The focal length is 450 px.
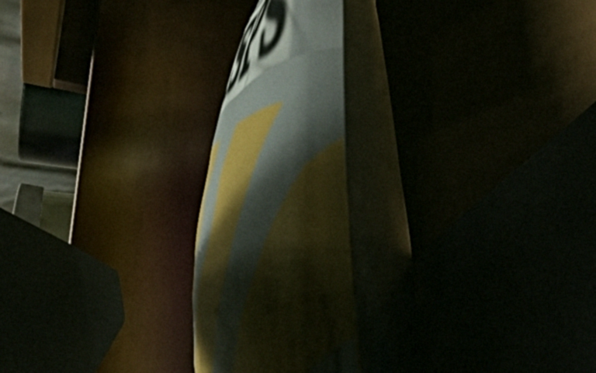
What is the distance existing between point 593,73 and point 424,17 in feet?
0.176

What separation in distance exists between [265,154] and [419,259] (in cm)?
3.1

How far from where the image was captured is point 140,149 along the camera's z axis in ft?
0.544

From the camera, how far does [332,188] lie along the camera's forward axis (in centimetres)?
6.1

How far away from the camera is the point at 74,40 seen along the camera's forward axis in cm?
18.4

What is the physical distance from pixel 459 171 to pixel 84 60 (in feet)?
0.505

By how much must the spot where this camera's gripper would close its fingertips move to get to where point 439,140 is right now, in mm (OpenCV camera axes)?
(44, -33, 27)

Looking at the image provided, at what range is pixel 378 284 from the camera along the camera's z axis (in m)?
0.059

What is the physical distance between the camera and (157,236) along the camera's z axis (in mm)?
162

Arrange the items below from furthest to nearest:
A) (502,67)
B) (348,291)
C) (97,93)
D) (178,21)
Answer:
(178,21) > (97,93) > (502,67) > (348,291)

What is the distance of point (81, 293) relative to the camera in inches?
2.86

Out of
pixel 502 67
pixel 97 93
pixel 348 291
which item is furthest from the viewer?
pixel 97 93

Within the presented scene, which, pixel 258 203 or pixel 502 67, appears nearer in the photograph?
pixel 258 203

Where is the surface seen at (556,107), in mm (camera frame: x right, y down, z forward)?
(52, -16, 91)

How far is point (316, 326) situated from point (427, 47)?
9.4cm

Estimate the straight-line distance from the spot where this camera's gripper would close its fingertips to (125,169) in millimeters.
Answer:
94

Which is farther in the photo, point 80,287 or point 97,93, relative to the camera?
point 97,93

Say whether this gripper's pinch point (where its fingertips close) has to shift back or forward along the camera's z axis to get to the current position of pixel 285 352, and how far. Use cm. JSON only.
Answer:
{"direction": "back", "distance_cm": 3.1}

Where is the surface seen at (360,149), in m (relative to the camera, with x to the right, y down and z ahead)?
(0.009, -0.005, 0.063)

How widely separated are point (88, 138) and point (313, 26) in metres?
0.117

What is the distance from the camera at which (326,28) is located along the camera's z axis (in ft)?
0.223

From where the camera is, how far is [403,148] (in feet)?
0.420

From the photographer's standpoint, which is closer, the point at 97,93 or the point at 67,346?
the point at 67,346

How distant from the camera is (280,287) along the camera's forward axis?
0.198ft

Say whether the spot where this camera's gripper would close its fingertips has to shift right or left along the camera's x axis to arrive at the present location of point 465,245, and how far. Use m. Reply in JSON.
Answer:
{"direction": "right", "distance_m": 0.028}

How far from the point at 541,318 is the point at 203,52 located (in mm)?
174

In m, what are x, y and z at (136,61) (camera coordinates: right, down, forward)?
(-0.061, -0.048, 0.173)
